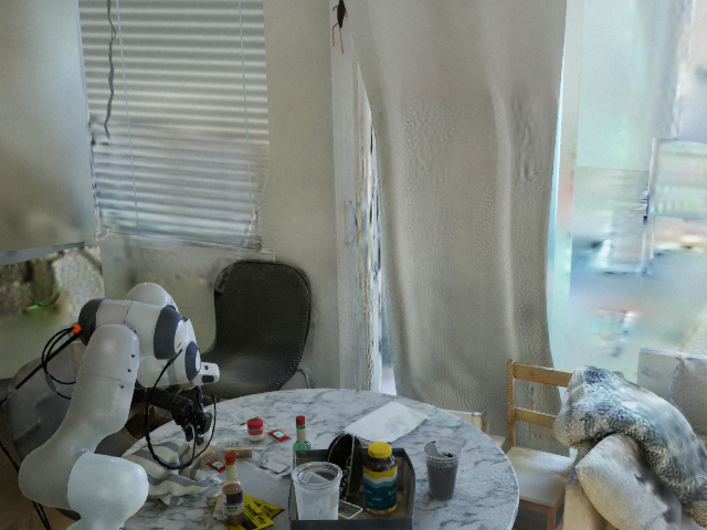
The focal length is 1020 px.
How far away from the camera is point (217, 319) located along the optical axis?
4125 millimetres

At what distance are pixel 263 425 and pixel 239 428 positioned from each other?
0.07 meters

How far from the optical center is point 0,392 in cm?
376.0

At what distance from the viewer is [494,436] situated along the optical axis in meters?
3.72

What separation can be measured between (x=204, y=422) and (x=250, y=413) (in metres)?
0.37

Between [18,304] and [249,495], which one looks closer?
[249,495]

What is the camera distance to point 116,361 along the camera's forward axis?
1.91 m

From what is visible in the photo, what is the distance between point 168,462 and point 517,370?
148.4 cm

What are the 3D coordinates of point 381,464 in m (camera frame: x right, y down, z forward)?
(0.066, 0.465, 2.368)

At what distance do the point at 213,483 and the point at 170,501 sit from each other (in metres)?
0.14

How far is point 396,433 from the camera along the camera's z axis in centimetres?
277.4

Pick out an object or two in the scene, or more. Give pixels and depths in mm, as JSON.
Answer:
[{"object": "cup", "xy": [445, 466], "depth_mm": 2424}, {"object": "yellow lidded jar", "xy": [378, 473], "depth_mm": 2366}, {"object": "white paper", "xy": [396, 415], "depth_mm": 2866}, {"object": "tub", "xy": [320, 506], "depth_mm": 2290}]

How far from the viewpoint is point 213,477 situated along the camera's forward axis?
258.1 cm

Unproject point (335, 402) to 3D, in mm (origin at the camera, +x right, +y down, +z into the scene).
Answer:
(-53, 402, 2971)

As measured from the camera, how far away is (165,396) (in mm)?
2495

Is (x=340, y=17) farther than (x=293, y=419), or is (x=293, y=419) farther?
(x=340, y=17)

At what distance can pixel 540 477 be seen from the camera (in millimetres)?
3449

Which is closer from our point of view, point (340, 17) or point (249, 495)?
point (249, 495)
